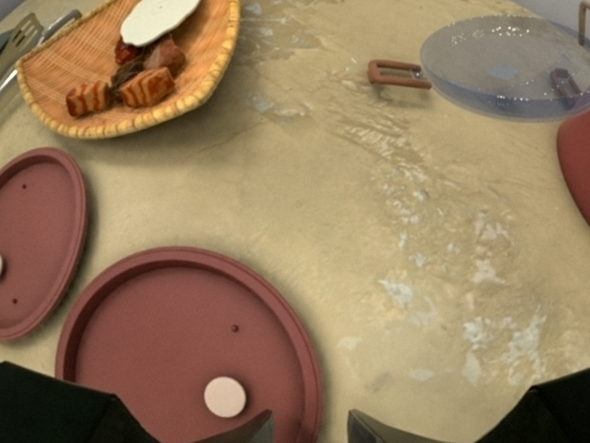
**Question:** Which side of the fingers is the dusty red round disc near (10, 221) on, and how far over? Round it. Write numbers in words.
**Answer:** left twenty-two centimetres

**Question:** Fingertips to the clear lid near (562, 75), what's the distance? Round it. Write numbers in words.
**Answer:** twenty-six centimetres

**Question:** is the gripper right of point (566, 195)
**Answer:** no

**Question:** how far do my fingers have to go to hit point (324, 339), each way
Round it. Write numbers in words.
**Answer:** right one centimetre, up zero centimetres, forward four centimetres

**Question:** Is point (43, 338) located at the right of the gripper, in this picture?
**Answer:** no

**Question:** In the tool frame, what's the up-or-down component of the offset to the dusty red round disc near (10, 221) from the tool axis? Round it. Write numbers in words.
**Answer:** up five centimetres

